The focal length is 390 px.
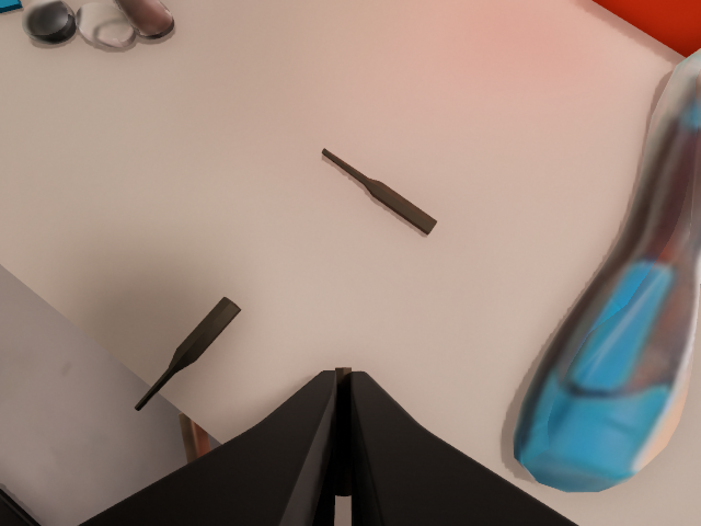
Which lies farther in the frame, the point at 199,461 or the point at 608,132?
the point at 608,132

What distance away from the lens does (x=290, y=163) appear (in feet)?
0.313

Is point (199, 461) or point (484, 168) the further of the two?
point (484, 168)

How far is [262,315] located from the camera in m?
0.090

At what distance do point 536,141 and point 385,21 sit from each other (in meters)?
0.049

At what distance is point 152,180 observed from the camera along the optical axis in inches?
3.70

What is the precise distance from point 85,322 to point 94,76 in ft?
0.199

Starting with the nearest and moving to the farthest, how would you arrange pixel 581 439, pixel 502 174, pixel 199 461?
pixel 199 461 < pixel 581 439 < pixel 502 174

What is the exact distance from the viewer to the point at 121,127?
9.6cm

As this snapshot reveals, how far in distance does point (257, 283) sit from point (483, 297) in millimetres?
52

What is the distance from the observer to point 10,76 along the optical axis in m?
0.097

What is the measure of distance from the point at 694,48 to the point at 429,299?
3.62 inches

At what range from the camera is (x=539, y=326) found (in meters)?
0.091

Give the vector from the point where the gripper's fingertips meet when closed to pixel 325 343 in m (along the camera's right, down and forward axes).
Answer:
(-0.004, -0.009, 0.009)

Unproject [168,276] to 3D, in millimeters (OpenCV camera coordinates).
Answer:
(-42, 3, 91)

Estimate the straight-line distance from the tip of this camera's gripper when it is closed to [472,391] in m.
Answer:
0.030

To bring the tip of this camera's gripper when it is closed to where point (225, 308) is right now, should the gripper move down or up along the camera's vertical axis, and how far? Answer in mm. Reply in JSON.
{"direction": "up", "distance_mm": 18}

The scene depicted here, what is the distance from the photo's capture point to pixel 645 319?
0.077m

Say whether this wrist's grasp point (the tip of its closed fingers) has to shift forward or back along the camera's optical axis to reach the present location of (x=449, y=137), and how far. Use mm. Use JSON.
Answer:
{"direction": "forward", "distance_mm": 17}

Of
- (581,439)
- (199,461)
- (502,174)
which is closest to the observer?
(199,461)

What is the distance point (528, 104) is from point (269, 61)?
2.60 inches

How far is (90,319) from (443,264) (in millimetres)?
82

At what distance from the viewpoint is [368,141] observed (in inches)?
3.80

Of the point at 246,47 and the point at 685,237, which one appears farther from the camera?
the point at 246,47

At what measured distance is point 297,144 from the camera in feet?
0.315

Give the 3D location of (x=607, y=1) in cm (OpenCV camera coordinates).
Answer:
(6.6, -6.7, 10.1)

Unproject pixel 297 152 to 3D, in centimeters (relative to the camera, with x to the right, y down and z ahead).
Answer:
(-1.3, -2.7, 9.6)
